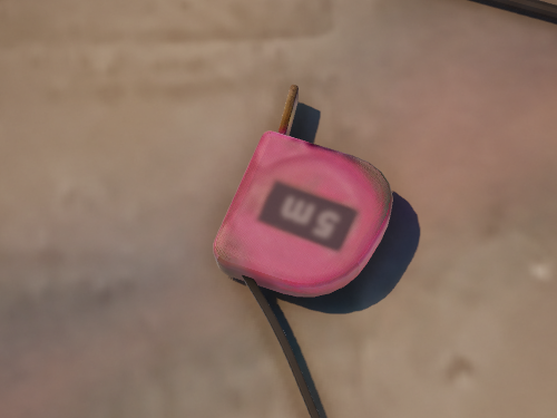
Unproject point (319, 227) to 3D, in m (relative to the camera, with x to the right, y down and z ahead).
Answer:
(0.018, 0.008, 0.543)

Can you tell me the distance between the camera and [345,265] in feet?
1.770

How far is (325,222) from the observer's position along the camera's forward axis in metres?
0.544

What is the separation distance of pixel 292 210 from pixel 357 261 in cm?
3.6

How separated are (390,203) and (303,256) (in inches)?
1.80

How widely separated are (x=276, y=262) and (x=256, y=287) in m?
0.019

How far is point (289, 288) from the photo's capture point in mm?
547

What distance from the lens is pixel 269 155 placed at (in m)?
0.553

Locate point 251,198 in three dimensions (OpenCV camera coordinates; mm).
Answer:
(-12, -4, 548)

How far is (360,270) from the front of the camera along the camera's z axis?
1.834 feet

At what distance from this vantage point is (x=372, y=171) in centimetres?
55.1

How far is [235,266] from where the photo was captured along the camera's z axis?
54.4 cm

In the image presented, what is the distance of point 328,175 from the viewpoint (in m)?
0.550

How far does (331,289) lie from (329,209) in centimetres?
3.7
